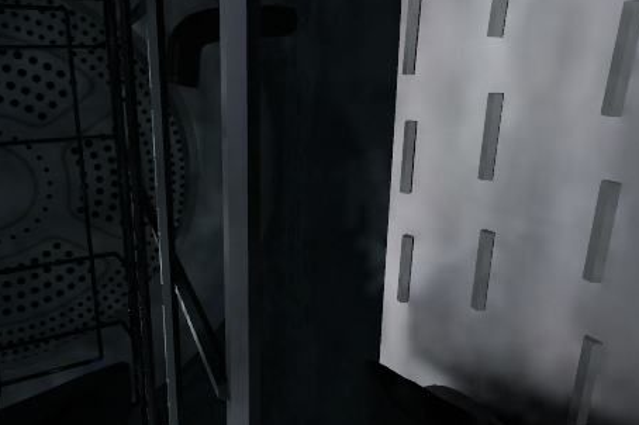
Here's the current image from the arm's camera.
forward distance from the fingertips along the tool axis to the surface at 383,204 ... 0.257 m
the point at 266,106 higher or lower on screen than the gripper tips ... higher
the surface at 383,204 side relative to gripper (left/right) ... right
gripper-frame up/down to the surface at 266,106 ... 0.013 m up
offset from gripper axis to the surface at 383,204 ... 0.078 m right, 0.047 m down
